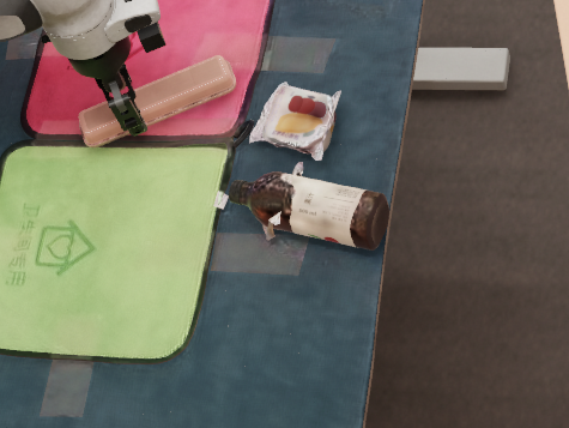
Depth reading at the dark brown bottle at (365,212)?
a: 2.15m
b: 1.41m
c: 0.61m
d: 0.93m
a
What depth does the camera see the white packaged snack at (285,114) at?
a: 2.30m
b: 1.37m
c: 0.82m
a
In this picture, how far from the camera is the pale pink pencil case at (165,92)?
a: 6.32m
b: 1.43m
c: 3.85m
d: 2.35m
d
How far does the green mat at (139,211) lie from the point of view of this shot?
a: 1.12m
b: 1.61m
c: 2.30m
c
